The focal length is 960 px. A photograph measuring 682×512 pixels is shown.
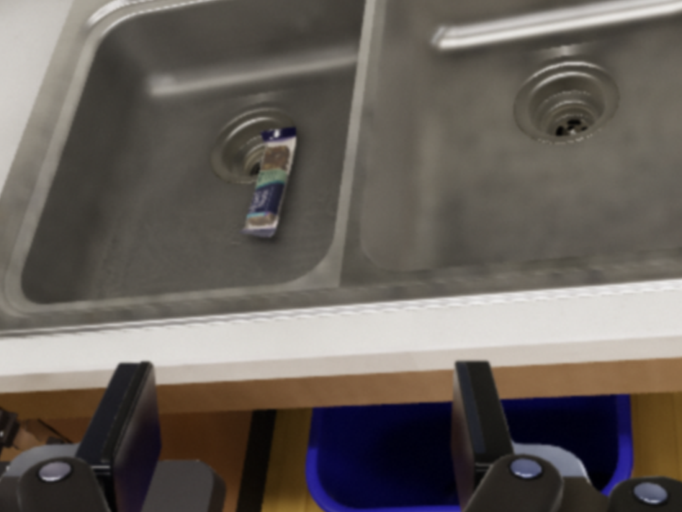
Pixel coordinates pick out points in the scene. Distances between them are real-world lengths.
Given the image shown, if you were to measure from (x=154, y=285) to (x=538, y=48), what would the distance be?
1.699 ft

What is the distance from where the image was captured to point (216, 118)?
48.34 inches

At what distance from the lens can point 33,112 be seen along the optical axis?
3.733 ft

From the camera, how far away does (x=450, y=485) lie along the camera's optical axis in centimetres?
162.5

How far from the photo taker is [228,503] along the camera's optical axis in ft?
5.280

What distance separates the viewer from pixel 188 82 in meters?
1.261

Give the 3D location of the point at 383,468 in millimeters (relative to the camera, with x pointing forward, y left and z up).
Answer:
(1383, -61, -305)

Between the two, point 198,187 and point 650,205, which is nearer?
point 650,205

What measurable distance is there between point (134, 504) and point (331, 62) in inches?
41.62

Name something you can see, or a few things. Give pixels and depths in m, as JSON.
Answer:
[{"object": "granola bar", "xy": [264, 226], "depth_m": 1.082}]

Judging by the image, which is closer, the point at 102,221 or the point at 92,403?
the point at 92,403

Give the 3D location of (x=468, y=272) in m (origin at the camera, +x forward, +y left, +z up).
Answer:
(0.826, -0.110, -0.014)

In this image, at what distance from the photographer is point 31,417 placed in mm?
1112

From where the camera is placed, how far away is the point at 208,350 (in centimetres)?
86.7

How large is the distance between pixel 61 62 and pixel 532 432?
2.815 feet

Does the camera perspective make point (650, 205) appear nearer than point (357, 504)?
Yes

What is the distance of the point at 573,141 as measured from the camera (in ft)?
3.365

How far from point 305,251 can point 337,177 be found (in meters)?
0.100
